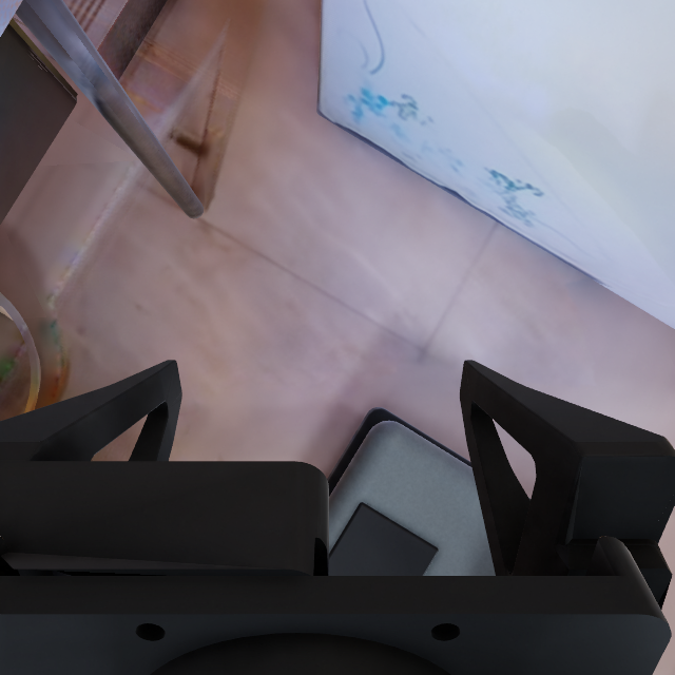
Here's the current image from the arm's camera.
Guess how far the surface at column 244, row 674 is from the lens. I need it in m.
The camera is 0.072 m from the surface at column 244, row 674.

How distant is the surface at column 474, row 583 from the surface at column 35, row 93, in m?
Roughly 0.601 m.

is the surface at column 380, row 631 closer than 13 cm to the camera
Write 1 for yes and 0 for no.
1

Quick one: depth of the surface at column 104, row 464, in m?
It's about 0.097 m away.

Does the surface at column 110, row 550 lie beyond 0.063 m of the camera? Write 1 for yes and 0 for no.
1

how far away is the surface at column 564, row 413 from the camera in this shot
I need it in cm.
11.8 cm.

